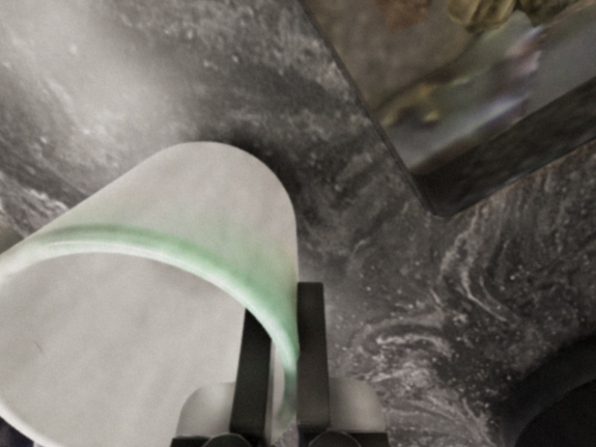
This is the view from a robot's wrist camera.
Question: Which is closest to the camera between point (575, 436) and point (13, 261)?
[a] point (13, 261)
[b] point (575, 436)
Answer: a

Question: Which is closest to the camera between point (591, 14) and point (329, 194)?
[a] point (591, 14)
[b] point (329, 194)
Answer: b

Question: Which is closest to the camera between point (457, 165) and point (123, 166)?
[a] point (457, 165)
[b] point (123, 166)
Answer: b

